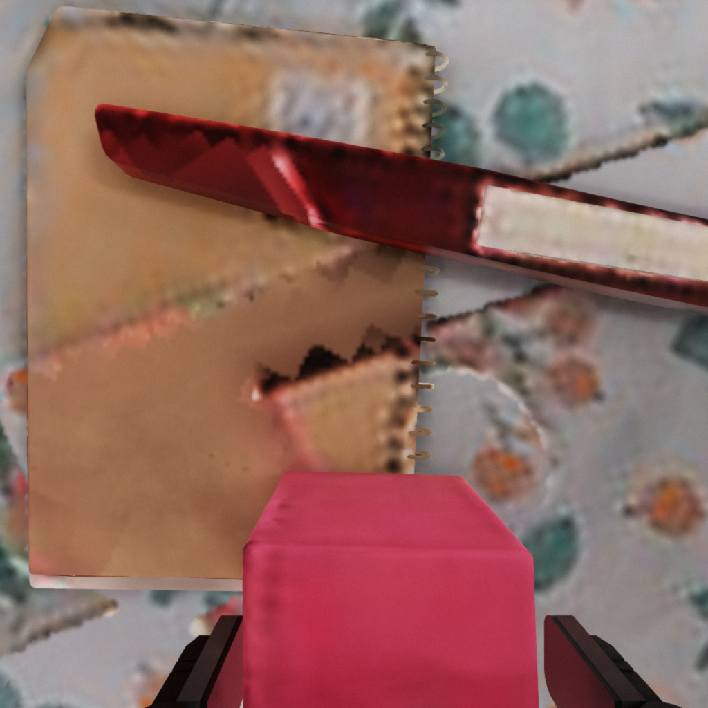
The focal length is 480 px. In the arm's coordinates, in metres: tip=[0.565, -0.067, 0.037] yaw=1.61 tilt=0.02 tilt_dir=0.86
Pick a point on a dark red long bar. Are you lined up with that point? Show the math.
Dark red long bar: at (623, 253)
Where the gripper would land: (383, 572)
Offset right in the picture ≈ 0.086 m
Offset up in the picture ≈ 0.120 m
Picture right, in the arm's axes = (cos(yaw), sin(yaw)) = (cos(1.61), sin(1.61)) = (-0.039, 0.999)
Picture up, in the arm's axes = (-sin(yaw), cos(yaw)) = (-0.999, -0.039)
Move = offset right × picture right + offset up × picture up = 0.086 × (-0.039, 0.999) + 0.120 × (-0.999, -0.039) = (-0.123, 0.081) m
Goal = tip + move = (0.565, -0.067) + (-0.123, 0.081) = (0.442, 0.014) m
Distance to move = √((-0.123)² + 0.081²) = 0.147 m
Lined up (within 0.02 m)? 0.147 ≥ 0.02, so no
